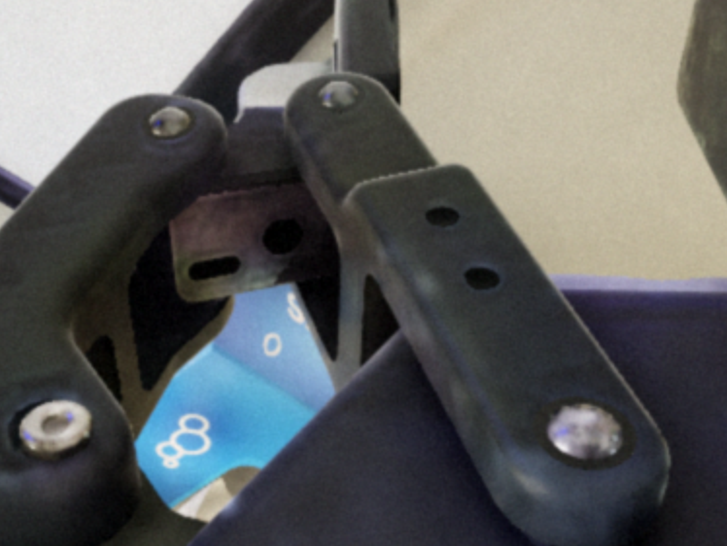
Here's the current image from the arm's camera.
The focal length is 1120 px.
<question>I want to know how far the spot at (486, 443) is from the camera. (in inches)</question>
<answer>approximately 3.2 in</answer>
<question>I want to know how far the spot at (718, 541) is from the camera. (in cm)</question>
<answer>approximately 8.0 cm</answer>
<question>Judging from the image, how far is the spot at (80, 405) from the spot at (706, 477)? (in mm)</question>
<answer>approximately 47 mm</answer>
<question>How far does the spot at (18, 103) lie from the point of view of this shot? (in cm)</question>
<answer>approximately 32.8 cm</answer>
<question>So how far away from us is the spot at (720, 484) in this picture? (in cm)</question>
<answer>approximately 8.4 cm</answer>
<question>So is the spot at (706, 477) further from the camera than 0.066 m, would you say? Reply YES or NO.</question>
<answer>YES</answer>
